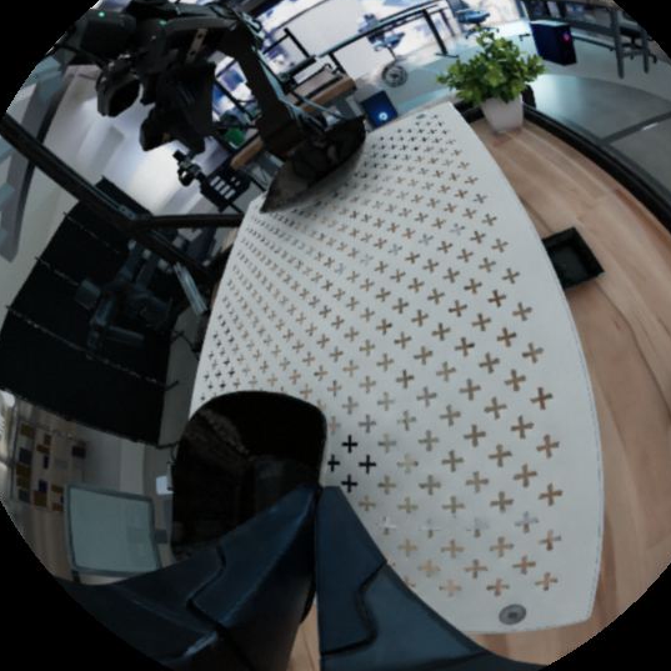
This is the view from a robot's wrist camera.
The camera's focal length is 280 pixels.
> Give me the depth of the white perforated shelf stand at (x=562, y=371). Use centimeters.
6.8 cm
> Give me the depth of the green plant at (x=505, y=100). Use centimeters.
23.9 cm
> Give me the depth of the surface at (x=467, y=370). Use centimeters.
8.9 cm
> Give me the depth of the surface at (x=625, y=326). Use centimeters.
14.8 cm
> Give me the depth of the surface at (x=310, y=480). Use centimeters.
8.6 cm
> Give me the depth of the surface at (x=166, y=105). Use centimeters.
18.5 cm
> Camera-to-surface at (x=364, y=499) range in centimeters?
9.2 cm
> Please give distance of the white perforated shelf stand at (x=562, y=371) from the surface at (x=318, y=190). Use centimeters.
16.6 cm
